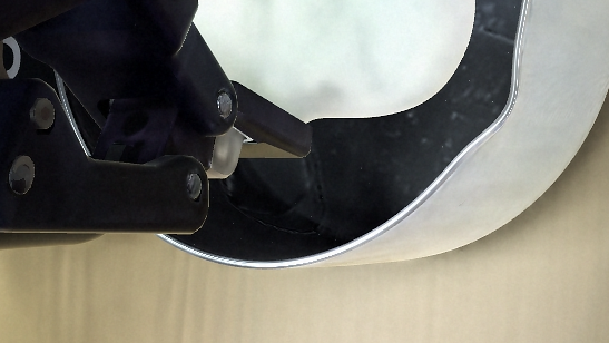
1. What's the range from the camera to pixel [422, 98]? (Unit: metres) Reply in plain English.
The depth of pixel [422, 98] is 0.264 m.
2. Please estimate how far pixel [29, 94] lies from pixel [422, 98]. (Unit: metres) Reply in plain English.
The distance of pixel [29, 94] from pixel [422, 98] is about 0.107 m.
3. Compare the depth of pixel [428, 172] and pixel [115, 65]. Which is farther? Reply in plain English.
Given pixel [428, 172] and pixel [115, 65], the farther one from the lens is pixel [428, 172].
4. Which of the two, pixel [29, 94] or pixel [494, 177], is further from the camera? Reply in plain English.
Given pixel [29, 94] and pixel [494, 177], the farther one from the lens is pixel [494, 177].
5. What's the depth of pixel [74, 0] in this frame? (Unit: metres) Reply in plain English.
In this image, the depth of pixel [74, 0] is roughly 0.197 m.
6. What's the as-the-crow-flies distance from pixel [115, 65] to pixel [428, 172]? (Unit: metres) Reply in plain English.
Pixel [115, 65] and pixel [428, 172] sit about 0.192 m from each other.
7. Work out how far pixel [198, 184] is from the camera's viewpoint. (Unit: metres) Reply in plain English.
The depth of pixel [198, 184] is 0.221 m.
